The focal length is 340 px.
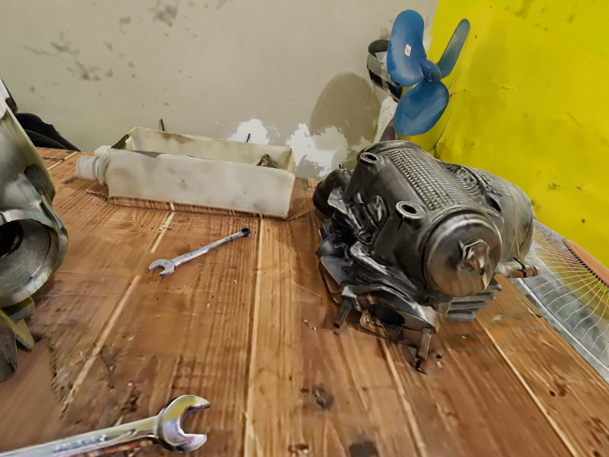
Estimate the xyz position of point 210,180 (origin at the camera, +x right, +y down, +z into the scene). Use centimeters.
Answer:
(-10.3, -5.3, 36.9)

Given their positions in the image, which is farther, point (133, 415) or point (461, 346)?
point (461, 346)

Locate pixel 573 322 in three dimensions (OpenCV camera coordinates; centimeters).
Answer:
(40.8, 14.3, 51.1)

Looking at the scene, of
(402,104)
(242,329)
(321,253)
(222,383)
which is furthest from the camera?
(402,104)

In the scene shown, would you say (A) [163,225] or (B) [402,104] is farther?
(B) [402,104]

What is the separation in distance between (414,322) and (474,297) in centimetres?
6.5

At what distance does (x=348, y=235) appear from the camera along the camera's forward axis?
294 millimetres

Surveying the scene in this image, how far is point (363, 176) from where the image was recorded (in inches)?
10.69

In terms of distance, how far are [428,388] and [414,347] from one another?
0.034 metres

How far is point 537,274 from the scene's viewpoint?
256 millimetres

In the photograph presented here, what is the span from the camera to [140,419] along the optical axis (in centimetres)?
18.1

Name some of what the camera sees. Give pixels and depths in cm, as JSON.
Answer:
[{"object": "wire fan guard", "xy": [585, 258], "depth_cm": 56.6}, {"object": "small combination wrench", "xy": [243, 232], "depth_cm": 34.8}, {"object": "cut jerry can", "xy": [197, 176], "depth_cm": 36.7}]

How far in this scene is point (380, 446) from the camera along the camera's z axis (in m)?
0.187

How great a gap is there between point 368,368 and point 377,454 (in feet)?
0.182

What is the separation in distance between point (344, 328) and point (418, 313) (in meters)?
0.059

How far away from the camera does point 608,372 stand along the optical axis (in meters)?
0.455

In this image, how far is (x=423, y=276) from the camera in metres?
0.224

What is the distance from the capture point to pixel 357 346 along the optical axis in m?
0.246
